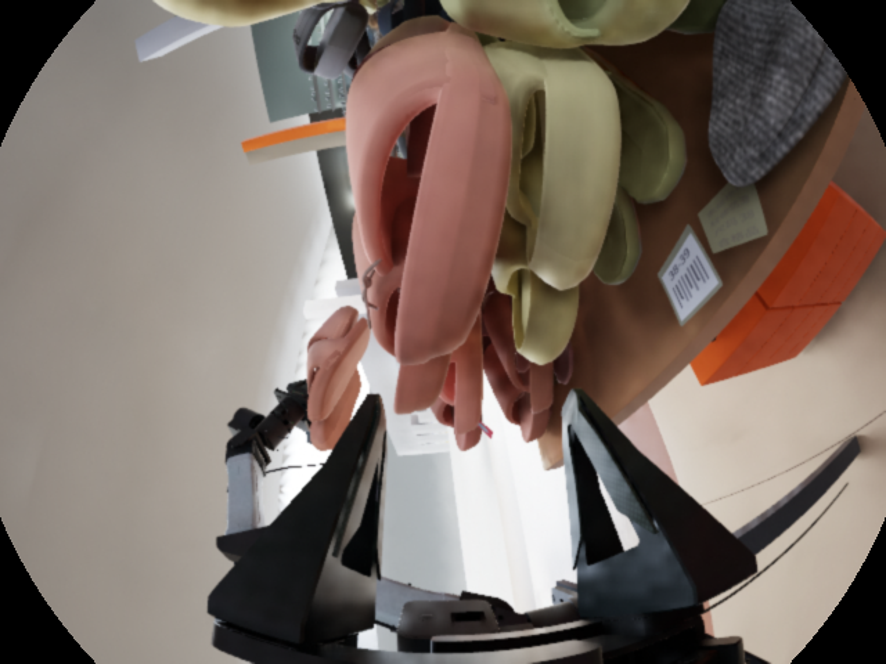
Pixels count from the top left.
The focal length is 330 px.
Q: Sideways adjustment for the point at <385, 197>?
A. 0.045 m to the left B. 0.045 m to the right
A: A
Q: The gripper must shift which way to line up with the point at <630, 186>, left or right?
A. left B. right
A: B
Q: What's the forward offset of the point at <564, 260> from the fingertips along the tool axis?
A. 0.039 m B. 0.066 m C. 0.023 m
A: A
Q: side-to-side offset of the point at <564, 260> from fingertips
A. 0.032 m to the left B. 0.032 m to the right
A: B
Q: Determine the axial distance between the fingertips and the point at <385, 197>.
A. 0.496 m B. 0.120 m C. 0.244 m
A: B
